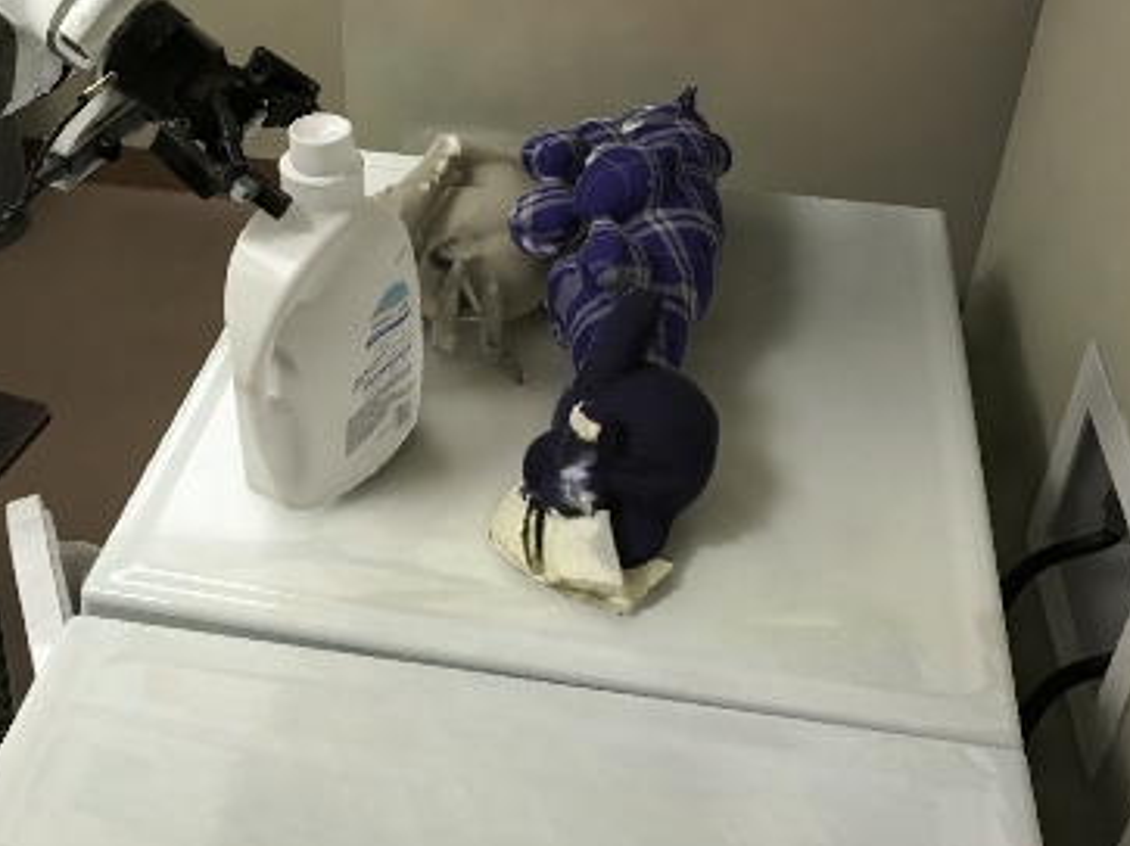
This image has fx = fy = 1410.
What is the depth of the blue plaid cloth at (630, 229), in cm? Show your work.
True span ≈ 19.1 cm
Edges: (510, 233), (724, 227)
Apparent span = √((724 - 510)² + (233 - 227)²) = 214 px
Depth = focal length · true span / apparent span = 1410 · 19.1 / 214 = 125.8 cm
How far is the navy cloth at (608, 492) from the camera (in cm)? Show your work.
True span ≈ 19.6 cm
Edges: (557, 591), (674, 367)
Apparent span = √((674 - 557)² + (591 - 367)²) = 253 px
Depth = focal length · true span / apparent span = 1410 · 19.6 / 253 = 109.2 cm
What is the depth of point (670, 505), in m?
1.048
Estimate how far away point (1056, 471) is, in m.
1.261
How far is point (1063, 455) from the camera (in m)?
1.247
